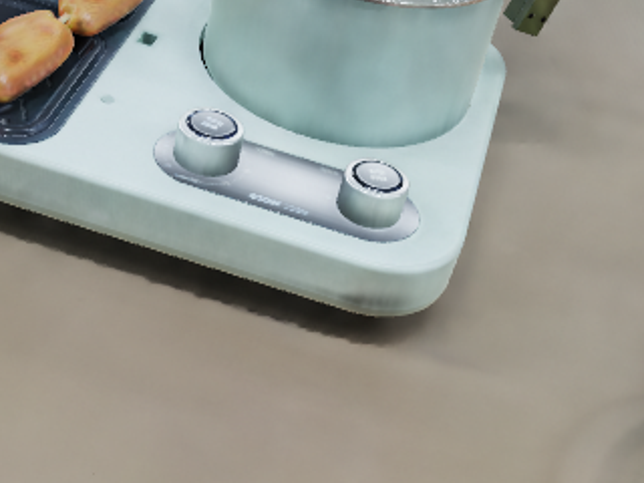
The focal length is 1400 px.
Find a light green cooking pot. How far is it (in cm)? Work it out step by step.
Pixel: (316, 85)
Edges: (211, 1), (476, 83)
Span in the image = sqrt((476 - 211)^2 + (83 - 1)^2) = 277 px
True span: about 14.8 cm
Distance = focal length * true span / span in the image = 1400 * 14.8 / 277 = 74.8 cm
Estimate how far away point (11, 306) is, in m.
0.664
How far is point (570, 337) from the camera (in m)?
0.735
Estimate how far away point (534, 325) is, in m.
0.736
